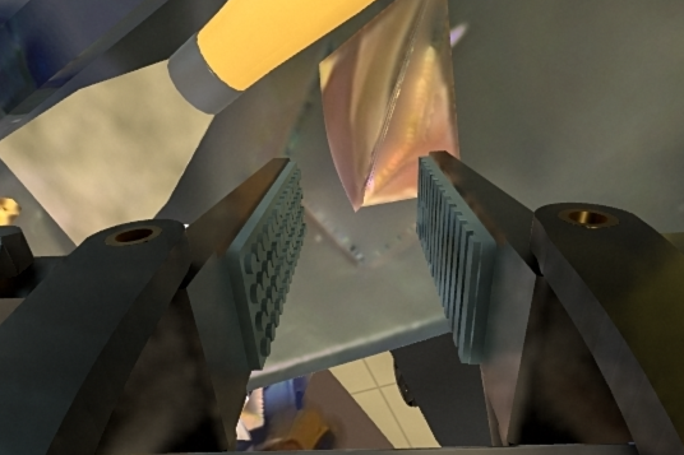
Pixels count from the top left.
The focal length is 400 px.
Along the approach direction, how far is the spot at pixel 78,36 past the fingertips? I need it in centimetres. The forward distance from the fingertips along the gripper's axis to the spot at pixel 78,36 is 3.8 centimetres.
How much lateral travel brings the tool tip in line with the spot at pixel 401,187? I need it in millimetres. To line the gripper up with the spot at pixel 401,187, it needs to move 14 millimetres to the right.
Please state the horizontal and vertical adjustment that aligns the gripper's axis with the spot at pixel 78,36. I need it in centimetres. The alignment correction needed for the spot at pixel 78,36 in gripper coordinates is 9.0 centimetres to the left and 4.2 centimetres up.
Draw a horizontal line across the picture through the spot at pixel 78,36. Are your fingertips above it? No.
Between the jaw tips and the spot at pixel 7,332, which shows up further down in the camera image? In the camera image, the spot at pixel 7,332 appears further down.
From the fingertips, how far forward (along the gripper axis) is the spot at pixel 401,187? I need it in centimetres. The forward distance from the fingertips along the gripper's axis to the spot at pixel 401,187 is 2.6 centimetres.
